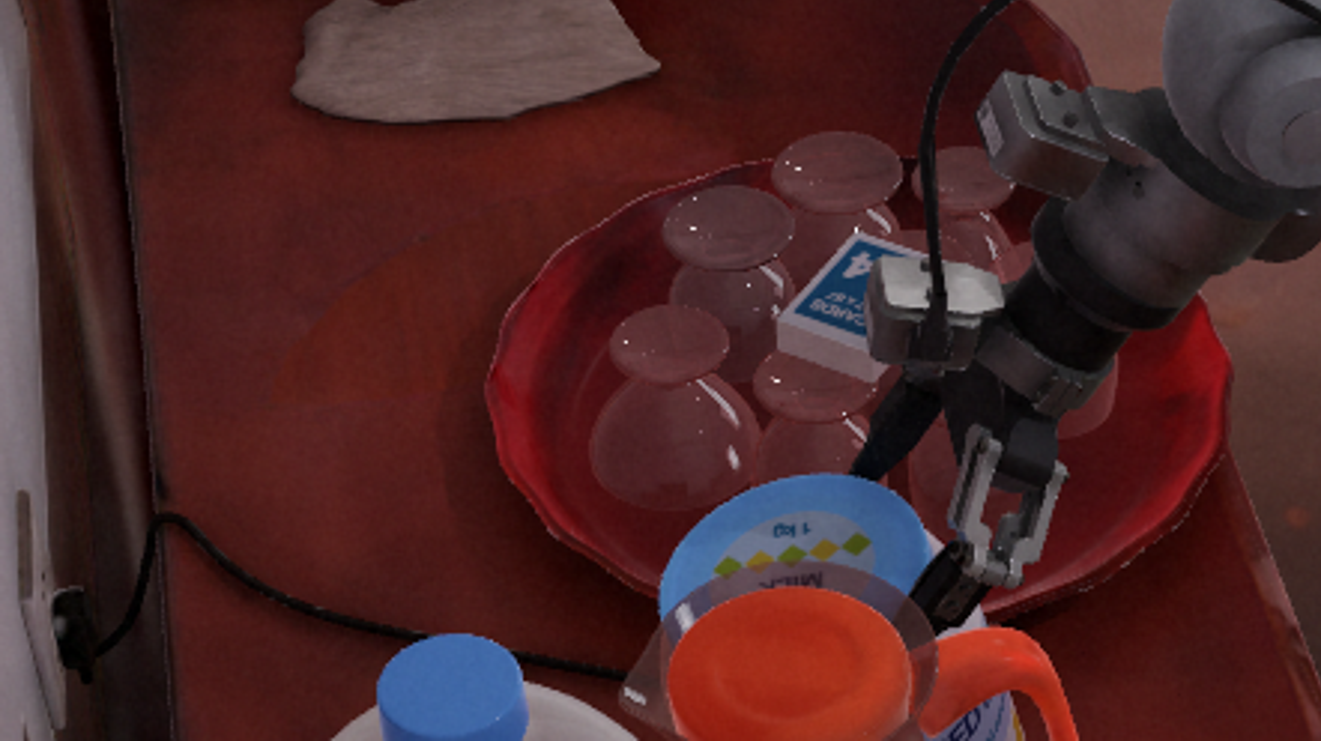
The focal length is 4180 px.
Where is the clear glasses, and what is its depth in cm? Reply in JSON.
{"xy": [656, 437], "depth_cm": 203.5}
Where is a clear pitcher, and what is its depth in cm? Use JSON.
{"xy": [960, 673], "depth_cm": 151.4}
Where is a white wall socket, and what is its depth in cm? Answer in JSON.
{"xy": [61, 628], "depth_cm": 205.6}
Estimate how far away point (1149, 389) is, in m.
2.098
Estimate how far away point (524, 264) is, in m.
2.206
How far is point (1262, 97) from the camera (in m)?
1.567
